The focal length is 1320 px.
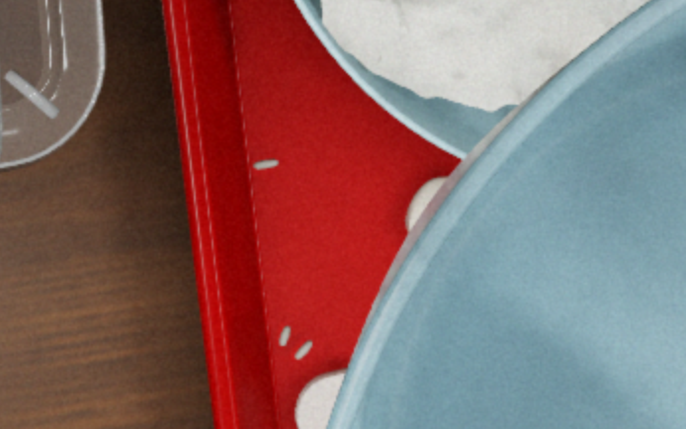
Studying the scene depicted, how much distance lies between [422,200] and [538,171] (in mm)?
183

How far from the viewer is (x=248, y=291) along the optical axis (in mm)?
324

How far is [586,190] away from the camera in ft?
0.475

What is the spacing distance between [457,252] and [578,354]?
1.9 cm

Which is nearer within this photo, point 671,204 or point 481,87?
point 671,204

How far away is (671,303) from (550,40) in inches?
6.44

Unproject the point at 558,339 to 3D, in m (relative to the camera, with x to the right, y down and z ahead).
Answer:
(0.024, 0.014, 0.147)

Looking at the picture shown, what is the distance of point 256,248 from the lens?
327 mm

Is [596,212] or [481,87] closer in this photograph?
[596,212]

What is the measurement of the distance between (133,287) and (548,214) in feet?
0.658

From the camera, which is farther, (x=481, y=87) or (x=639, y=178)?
(x=481, y=87)

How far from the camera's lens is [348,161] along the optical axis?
0.328 m

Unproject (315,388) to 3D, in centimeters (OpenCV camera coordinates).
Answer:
(-0.7, 4.3, 33.0)

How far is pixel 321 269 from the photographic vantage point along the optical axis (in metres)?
0.331

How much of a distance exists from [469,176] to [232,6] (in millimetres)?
231

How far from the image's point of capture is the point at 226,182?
316mm

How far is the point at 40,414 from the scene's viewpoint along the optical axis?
331 mm

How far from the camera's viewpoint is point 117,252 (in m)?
0.328

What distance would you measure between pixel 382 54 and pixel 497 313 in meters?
0.168

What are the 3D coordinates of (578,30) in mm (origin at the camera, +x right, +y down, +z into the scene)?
(54, -42, 301)

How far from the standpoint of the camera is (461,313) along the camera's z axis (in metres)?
0.145
